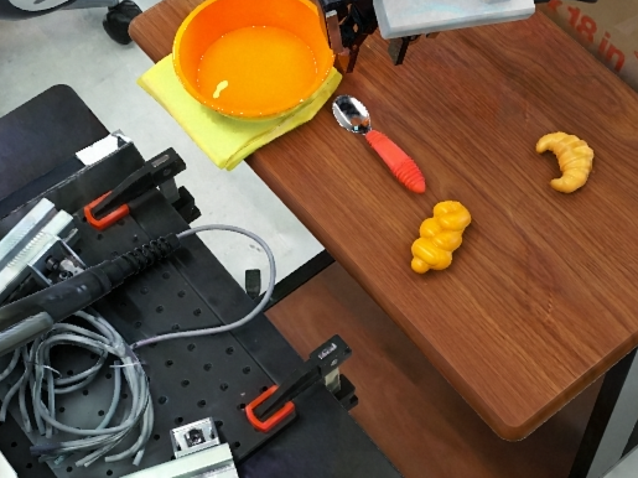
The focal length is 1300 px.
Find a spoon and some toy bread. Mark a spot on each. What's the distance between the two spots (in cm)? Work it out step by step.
Spoon: pixel (348, 104), depth ≈ 129.7 cm
Toy bread: pixel (430, 244), depth ≈ 118.6 cm
Offset across the image ≈ 15.2 cm
Depth offset = 129.7 − 118.6 = 11.1 cm
Distance = √(offset across the image² + depth offset²) = √(15.2² + 11.1²) = 18.8 cm
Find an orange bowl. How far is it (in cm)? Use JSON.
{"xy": [283, 27], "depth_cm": 134.3}
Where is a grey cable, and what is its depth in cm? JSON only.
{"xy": [141, 412], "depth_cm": 113.4}
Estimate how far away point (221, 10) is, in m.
1.33
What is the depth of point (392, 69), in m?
1.32
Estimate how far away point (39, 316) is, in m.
1.14
